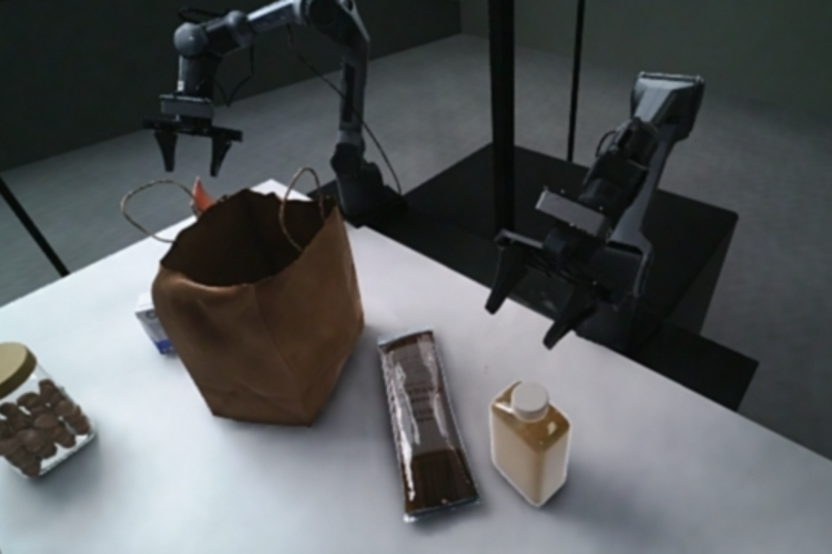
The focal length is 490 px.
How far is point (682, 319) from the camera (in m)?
1.053
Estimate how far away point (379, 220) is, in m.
1.109
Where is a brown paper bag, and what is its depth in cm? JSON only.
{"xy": [254, 329], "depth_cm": 57.3}
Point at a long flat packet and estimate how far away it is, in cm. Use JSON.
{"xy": [425, 482], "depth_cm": 59.5}
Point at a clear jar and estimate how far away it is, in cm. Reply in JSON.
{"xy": [17, 418], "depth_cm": 60.8}
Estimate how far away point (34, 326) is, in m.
0.888
